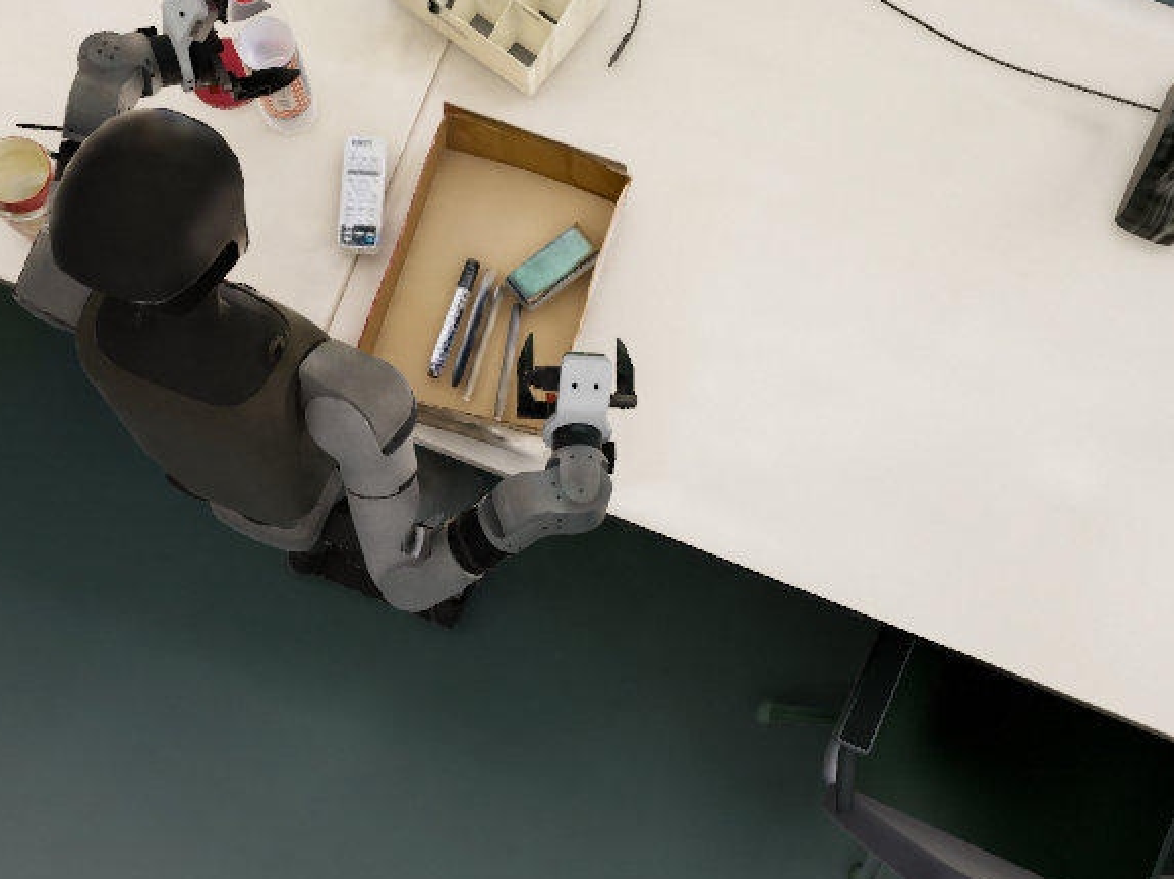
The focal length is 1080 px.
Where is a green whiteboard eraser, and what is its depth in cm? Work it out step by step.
Position in the image: (574, 263)
Edge pixels: (515, 297), (591, 238)
Span in pixels = sqrt((591 - 515)^2 + (297 - 238)^2) = 96 px
Physical span: about 11.1 cm
Depth = focal length * physical span / span in pixels = 1080 * 11.1 / 96 = 124.9 cm
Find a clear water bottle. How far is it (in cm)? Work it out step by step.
Position in the image: (259, 21)
Edge pixels: (244, 70), (300, 51)
Span in pixels = sqrt((300 - 244)^2 + (70 - 51)^2) = 59 px
Physical span: about 6.4 cm
Depth = focal length * physical span / span in pixels = 1080 * 6.4 / 59 = 117.2 cm
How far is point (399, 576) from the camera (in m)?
1.028
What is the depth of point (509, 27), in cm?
125.9
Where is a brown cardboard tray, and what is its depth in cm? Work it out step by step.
Position in the image: (527, 190)
Edge pixels: (440, 428), (539, 134)
Span in pixels = sqrt((539 - 440)^2 + (428 - 134)^2) = 310 px
Physical span: about 35.1 cm
Depth = focal length * physical span / span in pixels = 1080 * 35.1 / 310 = 122.3 cm
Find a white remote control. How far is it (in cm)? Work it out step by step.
Position in the image: (363, 204)
Edge pixels: (357, 254), (366, 136)
Span in pixels = sqrt((366 - 357)^2 + (254 - 136)^2) = 118 px
Physical span: about 14.1 cm
Depth = focal length * physical span / span in pixels = 1080 * 14.1 / 118 = 129.1 cm
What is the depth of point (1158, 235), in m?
1.271
